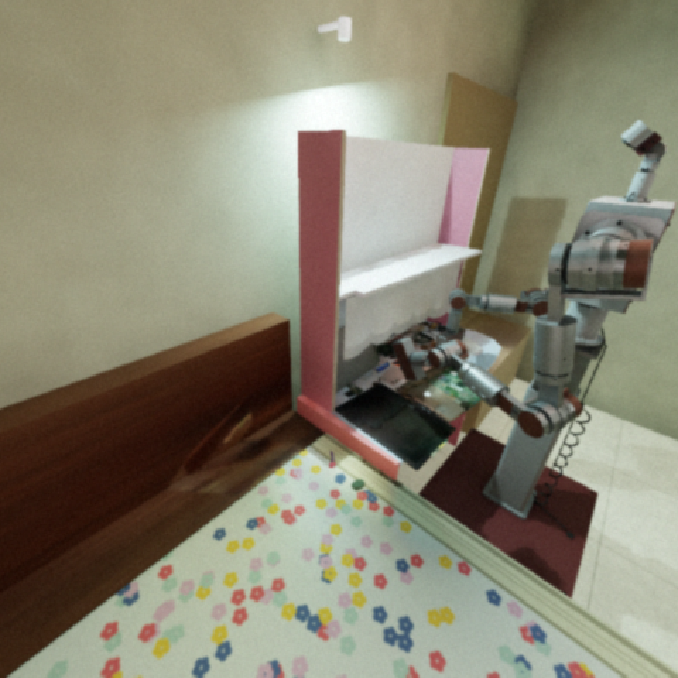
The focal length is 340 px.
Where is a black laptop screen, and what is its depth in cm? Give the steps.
Location: (408, 427)
Edge pixels: (360, 394), (437, 450)
Size in pixels = √((437 - 360)² + (450 - 394)²) = 95 px
Physical size ≈ 36.1 cm
Distance = focal length · physical size / size in pixels = 340 · 36.1 / 95 = 129.2 cm
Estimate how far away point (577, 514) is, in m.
1.39
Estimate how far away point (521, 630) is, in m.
0.75
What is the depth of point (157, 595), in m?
0.78
